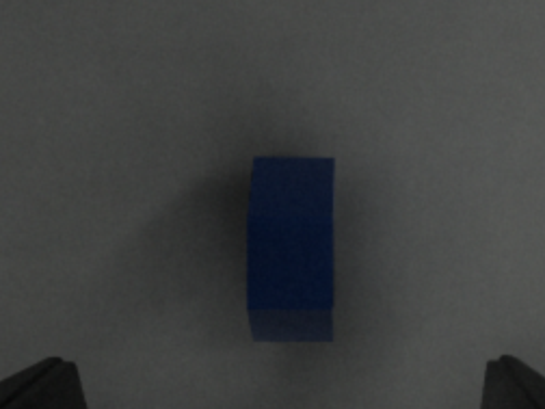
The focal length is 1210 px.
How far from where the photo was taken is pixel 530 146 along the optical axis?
0.150 metres

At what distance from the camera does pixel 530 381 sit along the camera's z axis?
0.336 feet

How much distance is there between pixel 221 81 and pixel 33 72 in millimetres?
23

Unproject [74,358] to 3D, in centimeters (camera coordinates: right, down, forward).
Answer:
(-2.5, 1.9, 15.4)

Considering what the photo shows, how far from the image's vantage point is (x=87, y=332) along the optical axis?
15.4cm

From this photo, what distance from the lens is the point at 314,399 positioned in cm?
15.3

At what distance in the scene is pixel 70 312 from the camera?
0.505 feet

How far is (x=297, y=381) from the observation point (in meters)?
0.153

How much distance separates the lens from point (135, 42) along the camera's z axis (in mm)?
152

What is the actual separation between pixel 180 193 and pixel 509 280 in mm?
43

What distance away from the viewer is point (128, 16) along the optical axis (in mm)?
151

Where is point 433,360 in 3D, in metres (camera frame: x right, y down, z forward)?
(0.020, 0.020, 0.152)

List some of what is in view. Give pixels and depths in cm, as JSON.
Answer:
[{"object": "blue block", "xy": [303, 247], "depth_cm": 12.5}]
